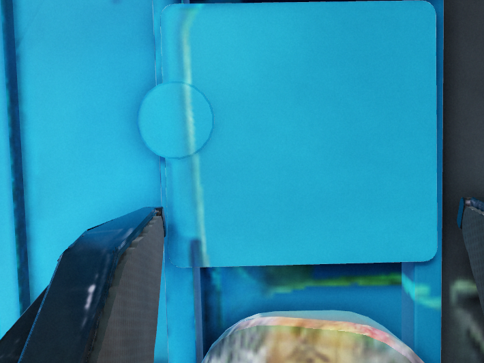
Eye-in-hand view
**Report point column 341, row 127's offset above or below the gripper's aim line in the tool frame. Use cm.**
1.2 cm up

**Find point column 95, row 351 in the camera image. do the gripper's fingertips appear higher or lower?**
higher

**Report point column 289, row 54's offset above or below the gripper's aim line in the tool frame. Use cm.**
2.3 cm up

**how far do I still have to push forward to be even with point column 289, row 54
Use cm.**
1.5 cm

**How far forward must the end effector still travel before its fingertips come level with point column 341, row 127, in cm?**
1.0 cm

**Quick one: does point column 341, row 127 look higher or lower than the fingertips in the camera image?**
higher

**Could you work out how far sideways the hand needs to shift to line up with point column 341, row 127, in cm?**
0.6 cm right

